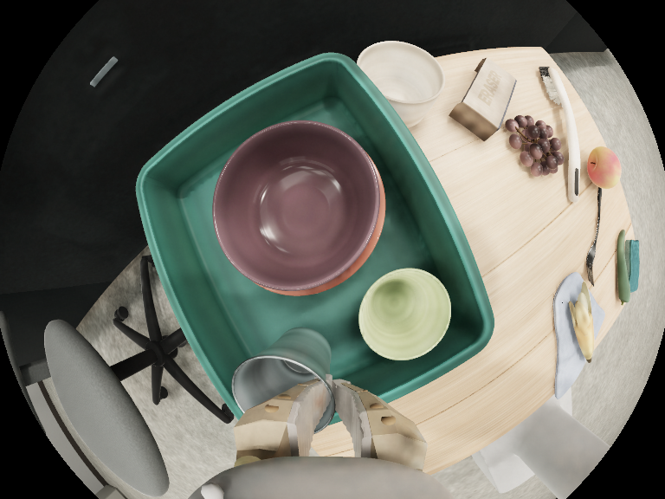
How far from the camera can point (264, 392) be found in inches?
7.10

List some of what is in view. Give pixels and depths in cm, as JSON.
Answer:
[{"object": "grey blue cloth", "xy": [568, 342], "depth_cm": 21.8}, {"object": "dark purple bowl", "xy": [324, 182], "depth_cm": 23.6}, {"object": "light green cup", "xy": [412, 315], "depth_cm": 23.8}, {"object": "office chair", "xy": [125, 413], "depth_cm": 21.7}, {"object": "dark purple grapes", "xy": [544, 145], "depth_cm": 20.5}]

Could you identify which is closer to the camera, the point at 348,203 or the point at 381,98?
the point at 381,98

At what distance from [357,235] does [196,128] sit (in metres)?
0.198

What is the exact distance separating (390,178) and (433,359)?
0.628 feet

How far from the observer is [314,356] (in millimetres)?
175

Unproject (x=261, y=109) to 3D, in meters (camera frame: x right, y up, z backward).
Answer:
(-0.077, 0.153, -0.219)

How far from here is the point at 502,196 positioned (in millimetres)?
242

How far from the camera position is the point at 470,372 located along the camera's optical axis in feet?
0.791

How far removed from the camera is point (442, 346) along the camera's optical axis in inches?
7.84

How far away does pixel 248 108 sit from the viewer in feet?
0.681

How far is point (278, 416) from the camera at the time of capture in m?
0.083

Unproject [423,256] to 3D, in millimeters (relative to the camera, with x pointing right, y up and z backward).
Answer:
(100, -8, -245)

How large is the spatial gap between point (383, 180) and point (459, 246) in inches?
4.56

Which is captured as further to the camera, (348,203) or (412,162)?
(348,203)

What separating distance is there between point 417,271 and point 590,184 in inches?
16.52

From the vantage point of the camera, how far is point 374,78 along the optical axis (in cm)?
24.6

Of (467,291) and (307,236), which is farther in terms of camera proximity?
(307,236)
